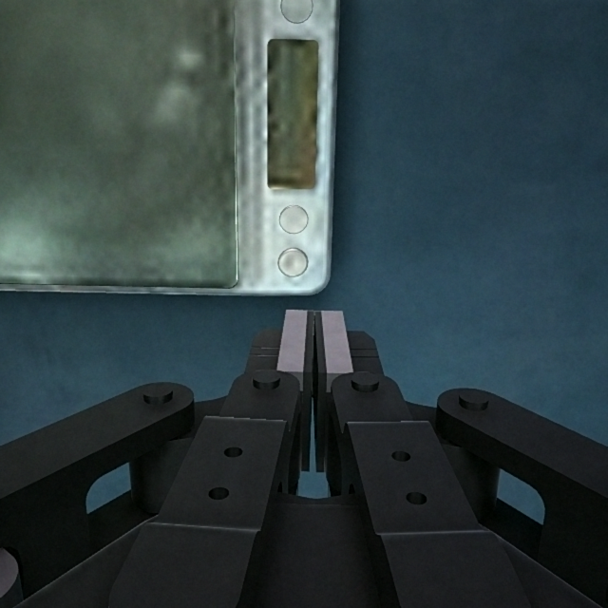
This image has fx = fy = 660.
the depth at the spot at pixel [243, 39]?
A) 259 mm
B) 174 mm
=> B
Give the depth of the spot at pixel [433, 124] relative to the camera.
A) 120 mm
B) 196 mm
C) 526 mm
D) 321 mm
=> B
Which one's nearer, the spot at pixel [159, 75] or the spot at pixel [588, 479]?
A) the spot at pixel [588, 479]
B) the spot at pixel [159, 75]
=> A
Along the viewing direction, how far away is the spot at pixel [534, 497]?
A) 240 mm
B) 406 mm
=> A
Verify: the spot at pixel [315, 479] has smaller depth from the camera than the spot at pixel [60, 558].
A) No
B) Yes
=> A
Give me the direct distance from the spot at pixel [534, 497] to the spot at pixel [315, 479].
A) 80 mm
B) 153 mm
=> A
